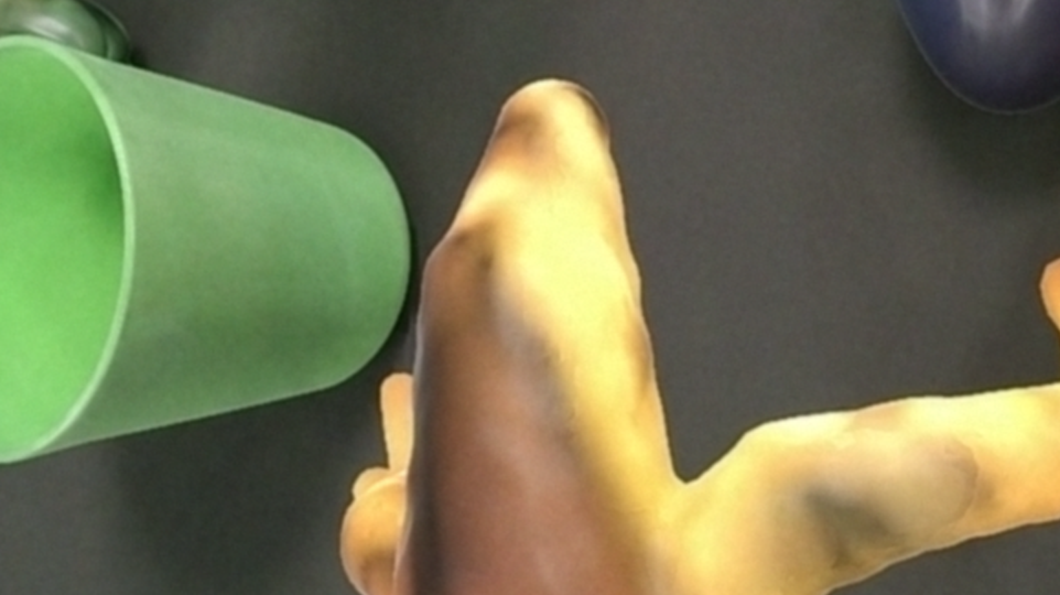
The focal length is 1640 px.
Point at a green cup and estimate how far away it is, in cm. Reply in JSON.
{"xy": [75, 246], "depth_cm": 34.1}
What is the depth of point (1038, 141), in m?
0.261
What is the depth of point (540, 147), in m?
0.143
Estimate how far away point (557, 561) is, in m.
0.130
